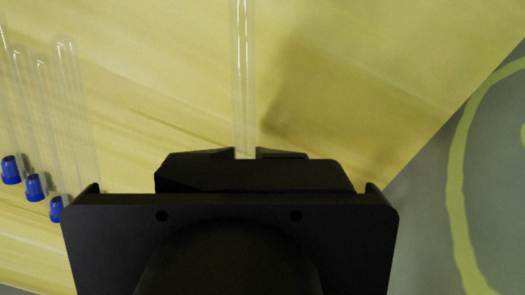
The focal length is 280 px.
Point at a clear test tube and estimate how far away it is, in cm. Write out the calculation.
Pixel: (242, 99)
Opposite edges: (229, 65), (257, 65)
Size in pixels = 257 - 229 = 28 px
Physical size: about 1.5 cm
Distance = focal length * physical size / size in pixels = 280 * 1.5 / 28 = 15.0 cm
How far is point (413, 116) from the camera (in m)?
0.210
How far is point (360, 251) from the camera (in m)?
0.087
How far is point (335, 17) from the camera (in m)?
0.179
